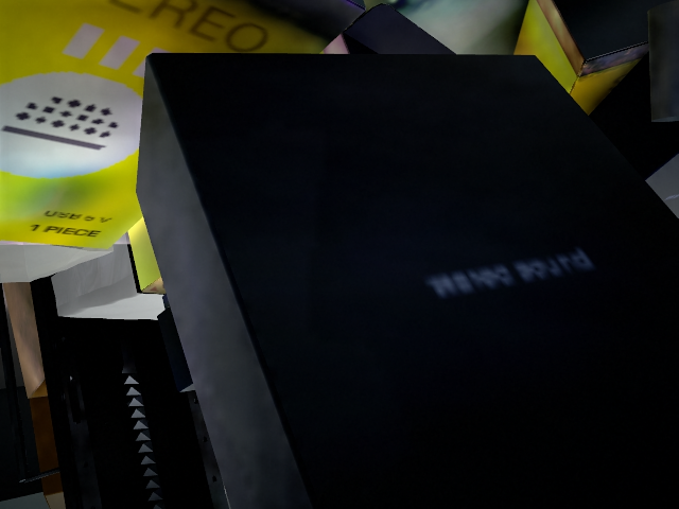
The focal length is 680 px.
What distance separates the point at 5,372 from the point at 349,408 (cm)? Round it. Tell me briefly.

It's about 67 cm.

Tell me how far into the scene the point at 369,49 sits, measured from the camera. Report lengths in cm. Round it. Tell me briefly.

The camera is 34 cm from the point at 369,49.

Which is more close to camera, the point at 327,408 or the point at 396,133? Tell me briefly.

The point at 327,408 is closer.

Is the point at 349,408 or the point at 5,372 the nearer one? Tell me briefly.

Going with the point at 349,408.

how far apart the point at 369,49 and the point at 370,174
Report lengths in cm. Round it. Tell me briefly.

I'd say 21 cm.

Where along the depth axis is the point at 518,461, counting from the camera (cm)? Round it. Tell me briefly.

Roughly 12 cm.

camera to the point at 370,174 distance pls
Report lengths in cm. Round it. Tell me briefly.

Around 16 cm.

